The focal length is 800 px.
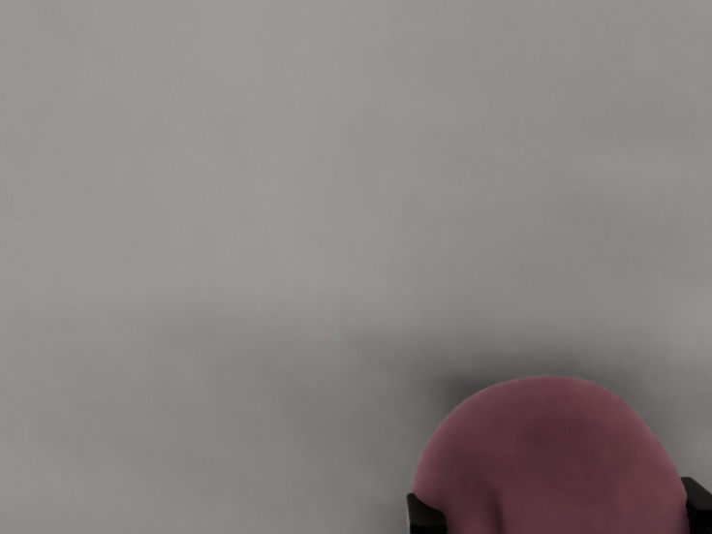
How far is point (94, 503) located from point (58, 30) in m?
0.17

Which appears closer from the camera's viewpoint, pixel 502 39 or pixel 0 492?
pixel 502 39

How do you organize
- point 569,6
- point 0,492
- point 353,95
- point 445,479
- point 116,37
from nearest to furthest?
1. point 445,479
2. point 569,6
3. point 353,95
4. point 116,37
5. point 0,492

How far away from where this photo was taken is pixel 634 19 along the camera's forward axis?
0.696 ft

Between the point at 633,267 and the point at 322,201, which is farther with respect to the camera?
the point at 322,201

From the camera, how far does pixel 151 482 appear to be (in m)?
0.29

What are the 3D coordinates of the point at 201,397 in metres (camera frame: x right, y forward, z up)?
(-0.053, 0.276, -0.045)

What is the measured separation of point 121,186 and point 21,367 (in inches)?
3.31

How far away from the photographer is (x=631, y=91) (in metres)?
0.21

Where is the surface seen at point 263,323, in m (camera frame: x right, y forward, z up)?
(-0.030, 0.263, -0.018)

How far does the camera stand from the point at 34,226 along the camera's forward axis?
0.29 m

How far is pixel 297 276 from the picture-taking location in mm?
257

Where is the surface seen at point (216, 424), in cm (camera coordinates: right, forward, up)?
(-4.8, 27.6, -5.4)

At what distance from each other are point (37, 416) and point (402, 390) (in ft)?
0.48

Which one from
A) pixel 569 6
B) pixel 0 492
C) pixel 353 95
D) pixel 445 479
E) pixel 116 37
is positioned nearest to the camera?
pixel 445 479

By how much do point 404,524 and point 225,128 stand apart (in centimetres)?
13.9

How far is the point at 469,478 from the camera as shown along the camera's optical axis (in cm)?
17.6

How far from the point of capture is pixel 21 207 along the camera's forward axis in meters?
0.29

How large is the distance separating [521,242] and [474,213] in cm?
1.6

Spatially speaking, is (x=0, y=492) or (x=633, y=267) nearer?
(x=633, y=267)

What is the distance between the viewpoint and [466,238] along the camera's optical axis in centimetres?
23.6

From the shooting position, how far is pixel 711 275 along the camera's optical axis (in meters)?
0.21

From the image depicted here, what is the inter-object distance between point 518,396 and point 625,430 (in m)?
0.02
